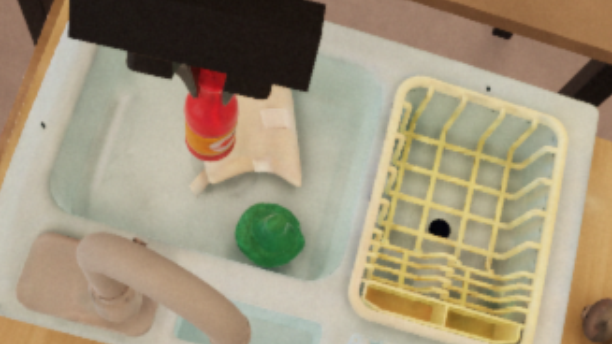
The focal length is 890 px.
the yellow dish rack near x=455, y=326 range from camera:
63 centimetres.
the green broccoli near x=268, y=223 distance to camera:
61 centimetres.
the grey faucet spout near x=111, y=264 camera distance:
41 centimetres.
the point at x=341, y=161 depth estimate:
68 centimetres.
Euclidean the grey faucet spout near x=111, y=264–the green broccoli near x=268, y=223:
22 centimetres.
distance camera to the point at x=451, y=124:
68 centimetres.
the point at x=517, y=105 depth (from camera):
65 centimetres.
